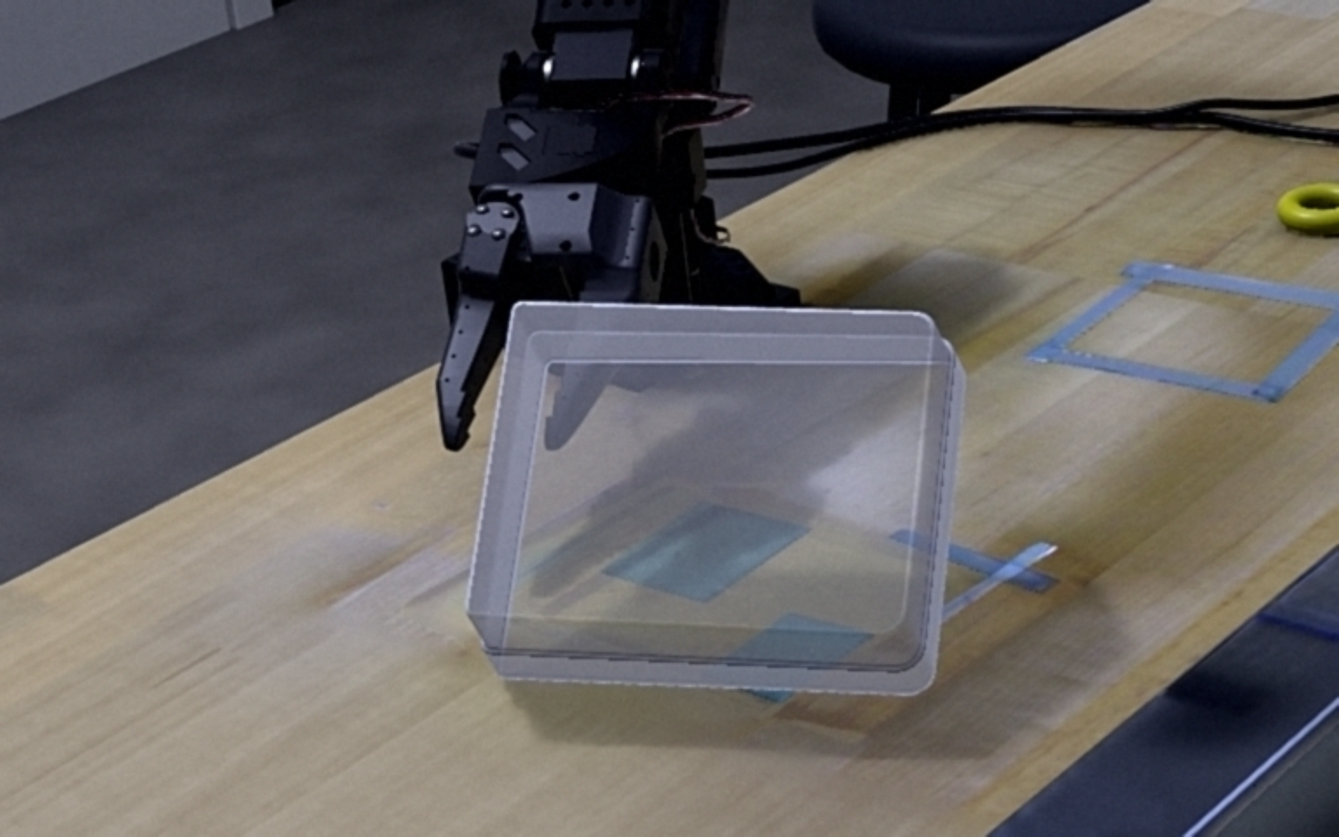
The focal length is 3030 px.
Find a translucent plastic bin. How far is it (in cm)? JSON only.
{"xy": [715, 490], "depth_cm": 96.8}
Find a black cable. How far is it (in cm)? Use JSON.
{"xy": [1041, 114], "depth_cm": 144.0}
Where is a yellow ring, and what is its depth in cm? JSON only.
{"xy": [1289, 210], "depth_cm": 128.9}
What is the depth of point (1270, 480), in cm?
108.9
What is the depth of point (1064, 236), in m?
1.315
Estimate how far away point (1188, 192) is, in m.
1.345
